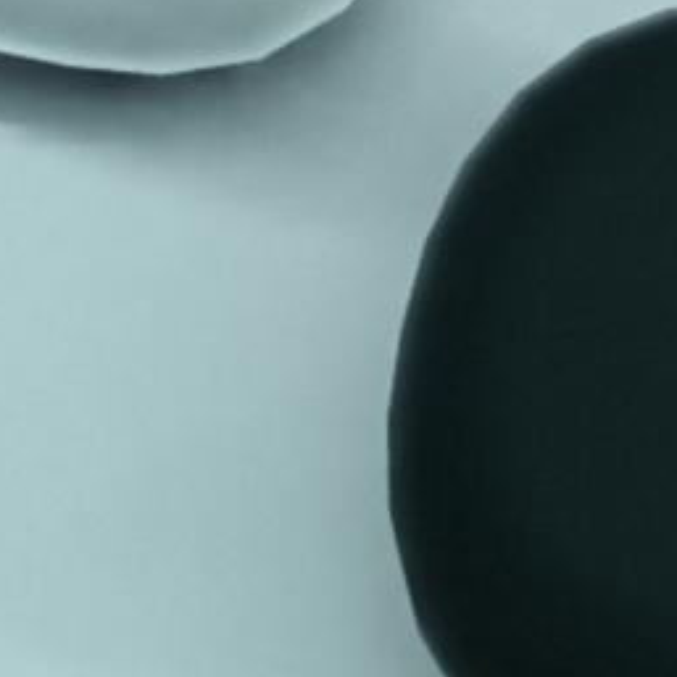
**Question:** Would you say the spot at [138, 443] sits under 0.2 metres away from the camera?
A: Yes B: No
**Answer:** B

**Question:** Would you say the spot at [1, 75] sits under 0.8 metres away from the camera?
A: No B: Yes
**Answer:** B

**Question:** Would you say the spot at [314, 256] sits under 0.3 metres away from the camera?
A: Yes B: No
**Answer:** B

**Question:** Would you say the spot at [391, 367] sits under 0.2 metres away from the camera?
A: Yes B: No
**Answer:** B

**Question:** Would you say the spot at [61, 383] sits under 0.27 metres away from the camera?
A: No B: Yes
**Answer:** A

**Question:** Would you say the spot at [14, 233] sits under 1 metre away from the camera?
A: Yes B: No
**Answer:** A

